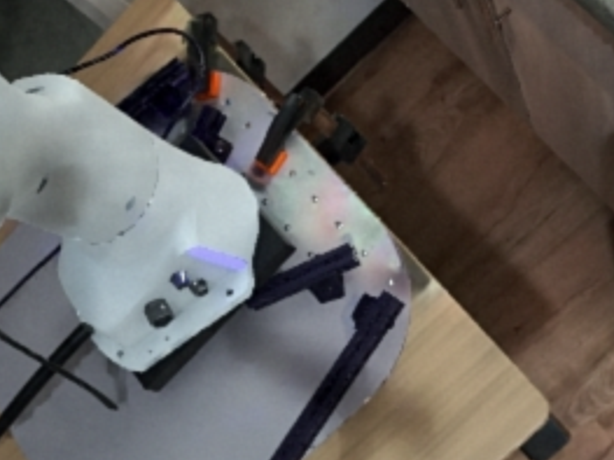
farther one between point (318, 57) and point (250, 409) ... Point (318, 57)
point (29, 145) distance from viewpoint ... 47.1 centimeters
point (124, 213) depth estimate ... 59.5 centimeters
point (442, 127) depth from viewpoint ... 165.4 centimeters
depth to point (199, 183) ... 66.7 centimeters
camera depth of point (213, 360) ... 75.6 centimeters
